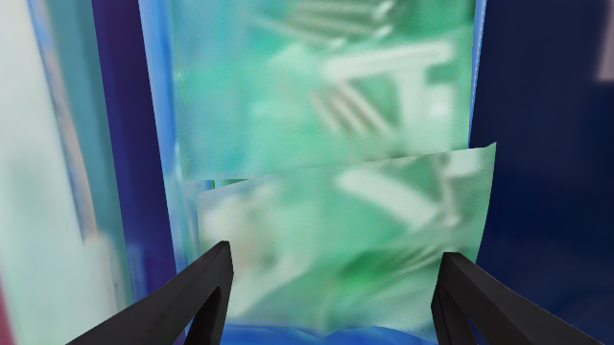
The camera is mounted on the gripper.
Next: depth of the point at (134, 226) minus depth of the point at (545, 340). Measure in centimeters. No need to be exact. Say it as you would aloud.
Eleven centimetres

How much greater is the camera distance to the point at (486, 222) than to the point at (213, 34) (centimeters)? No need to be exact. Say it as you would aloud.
Six centimetres

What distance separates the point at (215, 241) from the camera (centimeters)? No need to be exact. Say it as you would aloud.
Twelve centimetres

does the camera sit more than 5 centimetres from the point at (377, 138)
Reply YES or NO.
YES

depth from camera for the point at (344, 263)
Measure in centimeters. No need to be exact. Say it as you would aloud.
Ten centimetres

